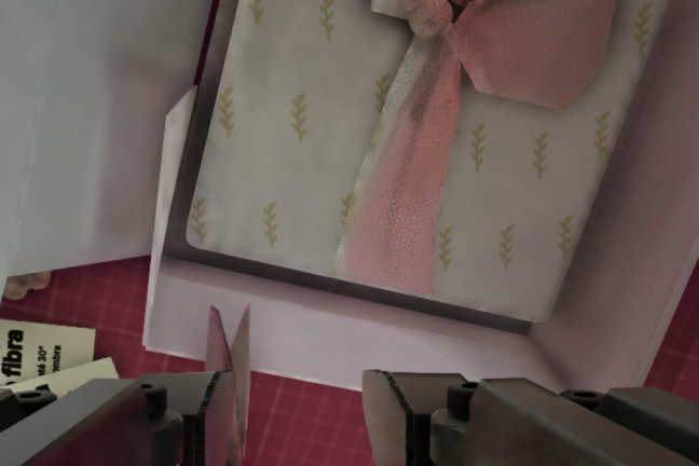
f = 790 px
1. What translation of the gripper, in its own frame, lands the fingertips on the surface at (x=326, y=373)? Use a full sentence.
It's 11 mm to the right, 18 mm down and 98 mm forward in the gripper's frame.
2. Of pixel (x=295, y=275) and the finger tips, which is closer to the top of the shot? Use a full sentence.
Pixel (x=295, y=275) is closer to the top edge than the finger tips.
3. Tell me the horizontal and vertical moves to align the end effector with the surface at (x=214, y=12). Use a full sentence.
To line the gripper up with the surface at (x=214, y=12), it should move 29 mm to the left and 109 mm up.
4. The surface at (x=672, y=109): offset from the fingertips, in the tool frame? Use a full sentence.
Move the gripper 134 mm to the right, 71 mm up and 117 mm forward.
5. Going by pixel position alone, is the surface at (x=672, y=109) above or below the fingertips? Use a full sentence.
In the picture, the surface at (x=672, y=109) is above the fingertips.
